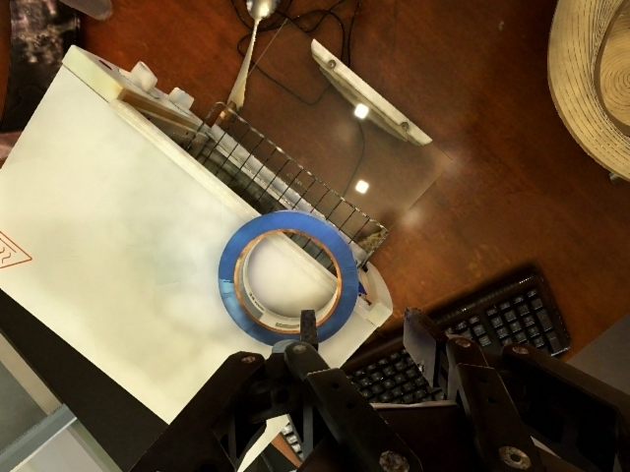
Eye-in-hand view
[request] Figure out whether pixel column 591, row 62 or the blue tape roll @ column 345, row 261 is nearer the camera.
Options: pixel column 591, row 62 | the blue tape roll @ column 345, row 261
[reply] the blue tape roll @ column 345, row 261
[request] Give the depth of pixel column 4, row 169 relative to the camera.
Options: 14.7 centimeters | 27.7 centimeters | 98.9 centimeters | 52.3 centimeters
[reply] 27.7 centimeters
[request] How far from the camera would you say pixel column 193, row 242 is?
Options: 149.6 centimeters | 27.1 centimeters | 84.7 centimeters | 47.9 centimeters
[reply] 27.1 centimeters
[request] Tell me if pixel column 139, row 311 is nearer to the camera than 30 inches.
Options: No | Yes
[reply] Yes
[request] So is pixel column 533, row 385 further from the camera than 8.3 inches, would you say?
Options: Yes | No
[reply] No
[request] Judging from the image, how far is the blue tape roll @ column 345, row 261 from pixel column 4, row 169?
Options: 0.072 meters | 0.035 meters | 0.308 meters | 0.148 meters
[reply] 0.308 meters
